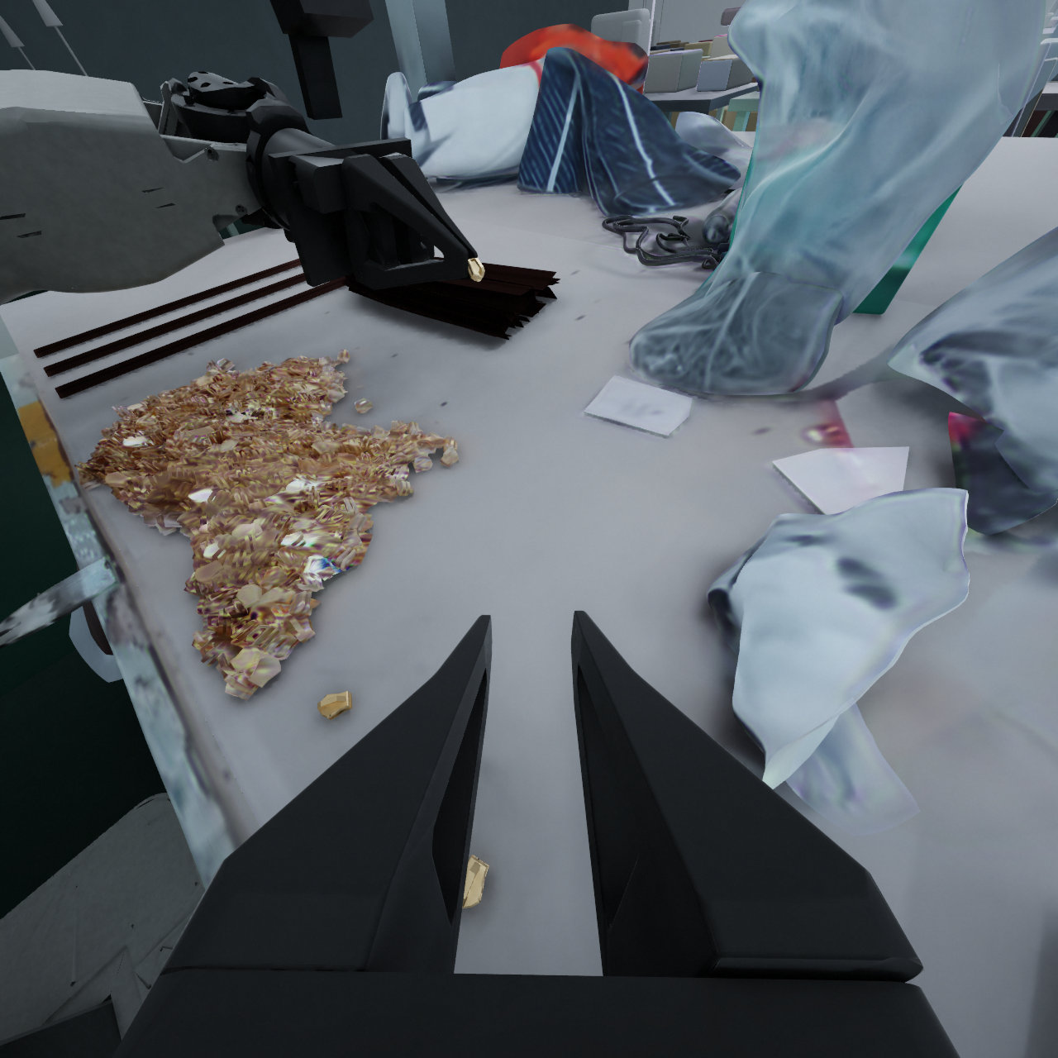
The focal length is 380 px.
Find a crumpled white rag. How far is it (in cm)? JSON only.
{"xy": [854, 615], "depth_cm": 13.2}
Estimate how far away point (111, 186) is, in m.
0.238
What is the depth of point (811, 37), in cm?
23.0
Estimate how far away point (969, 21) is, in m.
0.155
